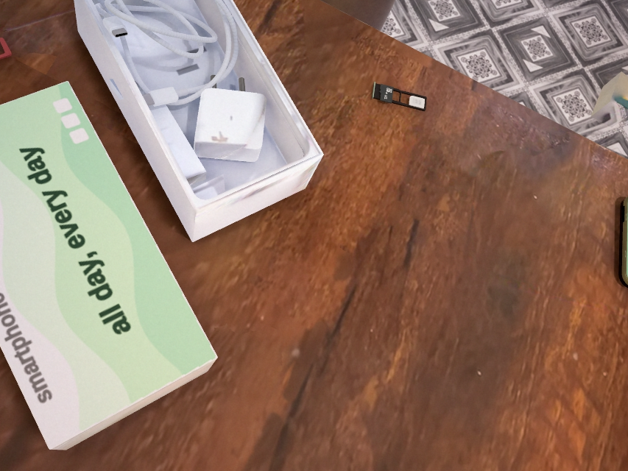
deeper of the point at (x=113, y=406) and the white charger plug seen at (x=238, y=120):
the white charger plug seen at (x=238, y=120)
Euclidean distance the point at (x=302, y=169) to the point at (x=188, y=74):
5 in
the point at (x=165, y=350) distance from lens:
11 in
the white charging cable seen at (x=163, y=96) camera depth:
14 in
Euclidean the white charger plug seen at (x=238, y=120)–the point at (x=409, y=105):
6 in
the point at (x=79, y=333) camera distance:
11 in
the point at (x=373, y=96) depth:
17 in
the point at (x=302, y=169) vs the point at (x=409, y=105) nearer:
the point at (x=302, y=169)
